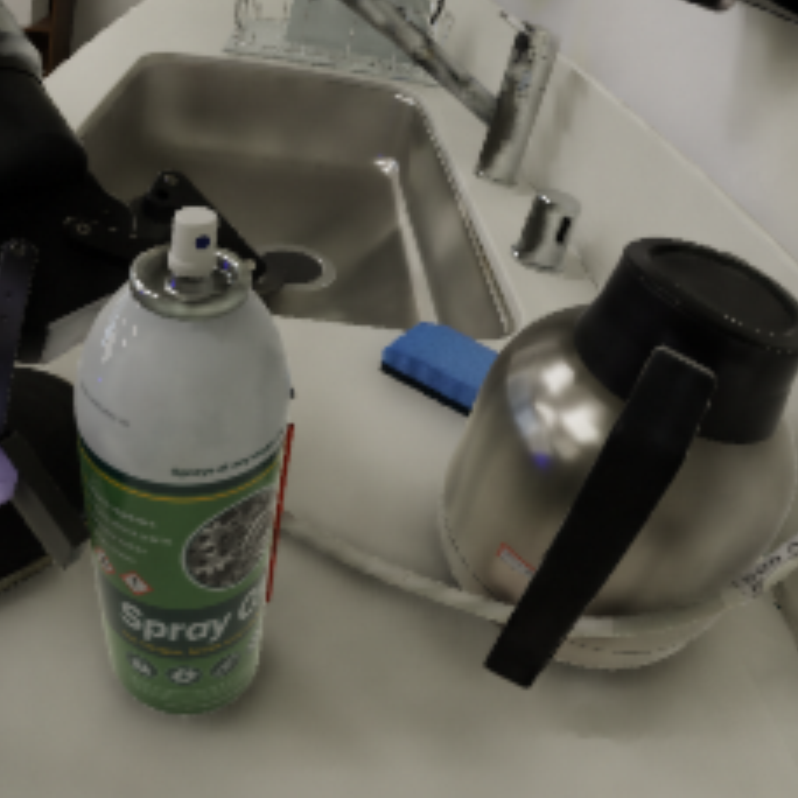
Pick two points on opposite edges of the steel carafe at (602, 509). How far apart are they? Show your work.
Actual size: about 15.4 cm
Edges: (514, 684), (699, 321)
Size in the image = sqrt((699 - 514)^2 + (684 - 321)^2) = 407 px
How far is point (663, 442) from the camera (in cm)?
22.3
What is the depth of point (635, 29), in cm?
65.8
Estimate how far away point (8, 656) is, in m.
0.254
